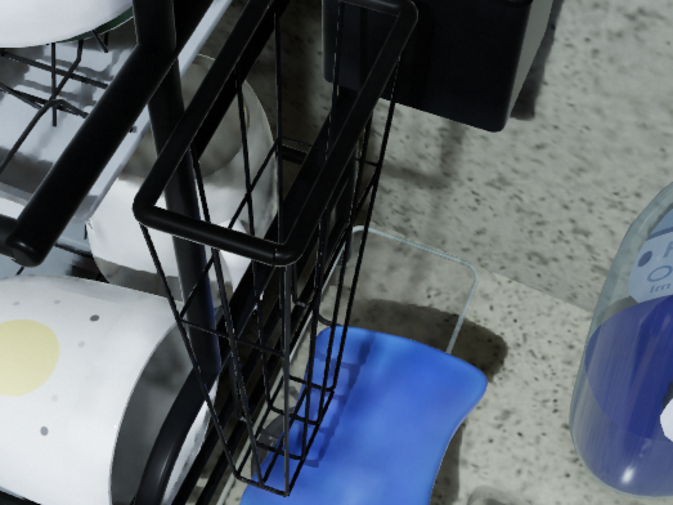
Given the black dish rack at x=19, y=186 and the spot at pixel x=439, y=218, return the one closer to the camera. the black dish rack at x=19, y=186
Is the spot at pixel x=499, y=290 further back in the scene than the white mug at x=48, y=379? yes
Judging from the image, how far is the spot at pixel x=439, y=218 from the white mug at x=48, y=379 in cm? 28.4 cm
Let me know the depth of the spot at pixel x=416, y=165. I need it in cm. 67.8 cm
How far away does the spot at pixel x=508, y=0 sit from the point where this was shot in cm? 43.3 cm
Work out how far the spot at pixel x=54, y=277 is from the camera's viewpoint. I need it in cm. 54.0 cm
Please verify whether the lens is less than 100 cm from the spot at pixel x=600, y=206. yes
